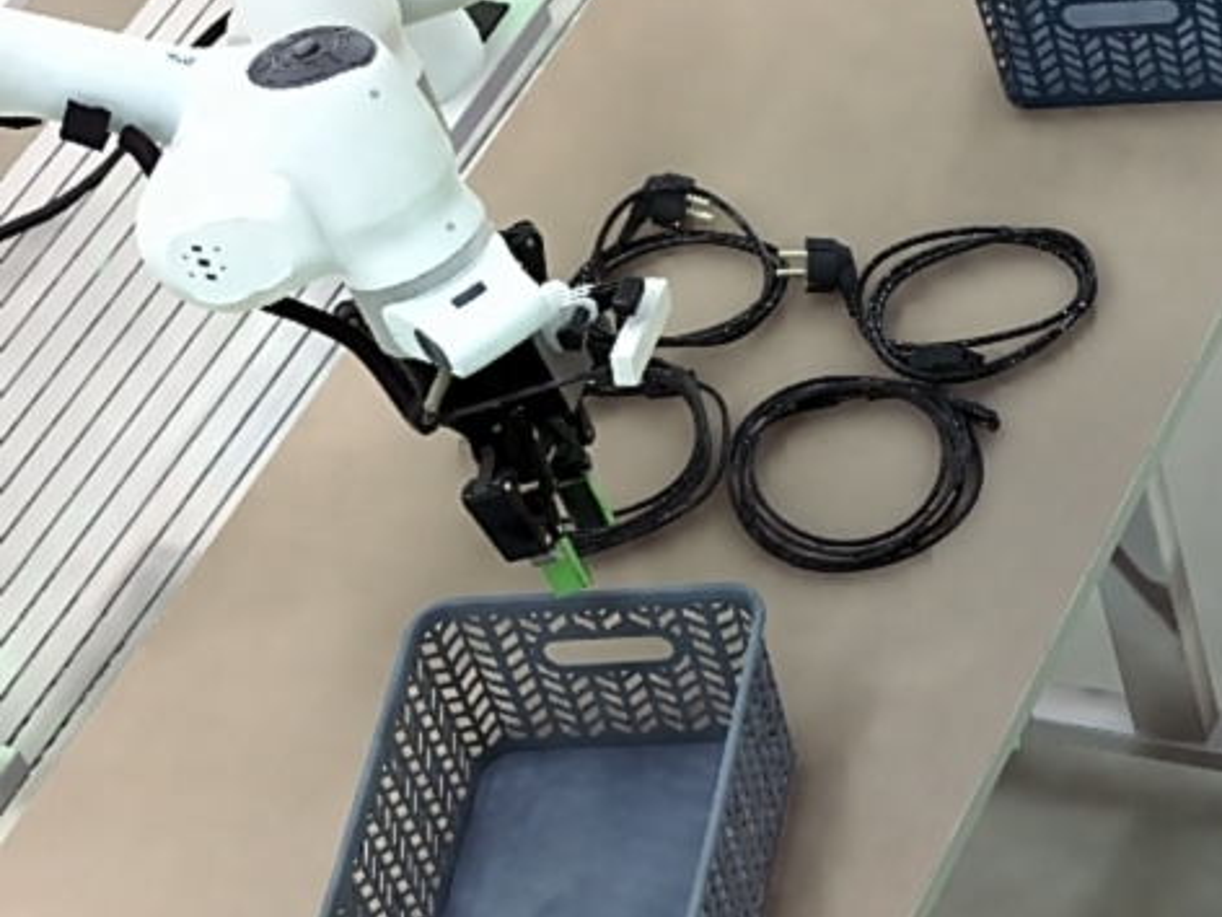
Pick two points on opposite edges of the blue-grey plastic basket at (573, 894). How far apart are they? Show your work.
True size ≈ 24.2 cm
Edge pixels: (352, 809), (768, 895)
Size in the image = sqrt((768 - 352)^2 + (895 - 809)^2) = 425 px
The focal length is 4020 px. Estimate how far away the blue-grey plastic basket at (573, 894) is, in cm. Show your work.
Depth = focal length * true size / size in the image = 4020 * 24.2 / 425 = 228.9 cm
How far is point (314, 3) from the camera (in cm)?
240.4
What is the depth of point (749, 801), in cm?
230.1
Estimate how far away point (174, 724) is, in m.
2.549
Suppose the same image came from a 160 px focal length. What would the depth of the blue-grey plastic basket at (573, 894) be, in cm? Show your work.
Depth = focal length * true size / size in the image = 160 * 24.2 / 425 = 9.1 cm
